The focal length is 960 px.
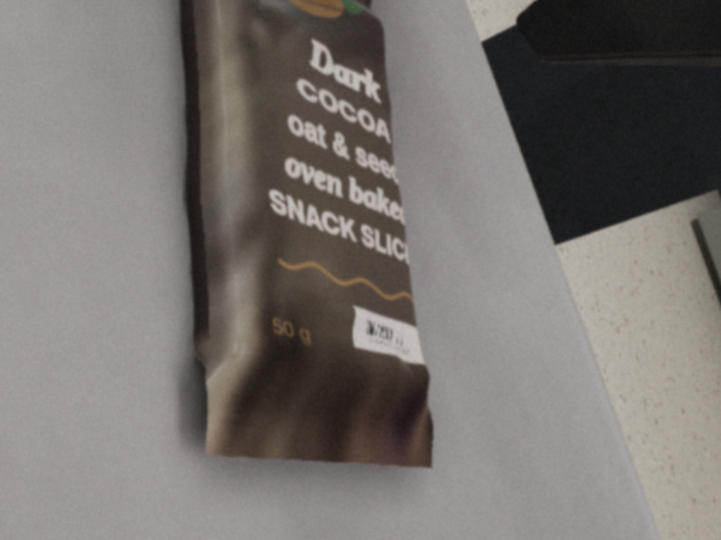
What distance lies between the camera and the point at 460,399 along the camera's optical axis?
0.765 ft

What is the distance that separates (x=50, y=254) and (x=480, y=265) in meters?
0.14

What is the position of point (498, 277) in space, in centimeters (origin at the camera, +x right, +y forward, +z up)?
(3.8, 26.7, -0.2)

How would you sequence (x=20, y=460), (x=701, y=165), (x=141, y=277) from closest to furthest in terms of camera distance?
(x=20, y=460) < (x=141, y=277) < (x=701, y=165)

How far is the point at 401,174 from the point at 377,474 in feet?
0.26

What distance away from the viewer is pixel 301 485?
0.18 metres

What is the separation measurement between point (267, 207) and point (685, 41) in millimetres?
83

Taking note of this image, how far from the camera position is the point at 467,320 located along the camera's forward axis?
24.7 cm

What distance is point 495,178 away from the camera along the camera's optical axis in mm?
284

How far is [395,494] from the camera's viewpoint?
0.20m

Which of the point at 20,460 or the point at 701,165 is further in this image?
the point at 701,165

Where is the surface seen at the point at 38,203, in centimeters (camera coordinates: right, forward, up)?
(-5.2, 15.2, 1.1)

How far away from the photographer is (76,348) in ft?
0.49

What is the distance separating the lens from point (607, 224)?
0.61 meters

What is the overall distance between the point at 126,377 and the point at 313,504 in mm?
48

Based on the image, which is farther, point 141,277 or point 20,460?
point 141,277

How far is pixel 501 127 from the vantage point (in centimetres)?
29.7
